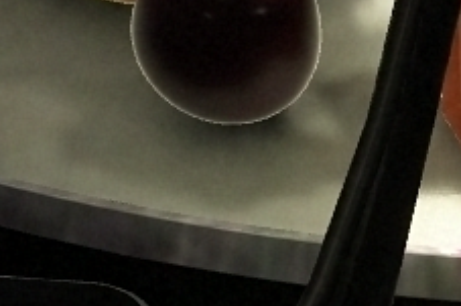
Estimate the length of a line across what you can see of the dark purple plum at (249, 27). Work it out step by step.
Real span ≈ 5.3 cm
Endpoints: (129, 27), (320, 27)
Span in the image = 320 − 129 = 191 px
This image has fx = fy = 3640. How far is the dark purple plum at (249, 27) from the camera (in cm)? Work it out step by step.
Distance = focal length × real span / span in the image = 3640 × 5.3 / 191 = 101.0 cm
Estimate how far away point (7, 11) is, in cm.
108.4
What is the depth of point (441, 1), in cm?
59.5
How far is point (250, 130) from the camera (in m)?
1.027
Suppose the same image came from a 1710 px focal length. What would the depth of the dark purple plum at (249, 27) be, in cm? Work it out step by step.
Distance = focal length × real span / span in the image = 1710 × 5.3 / 191 = 47.5 cm
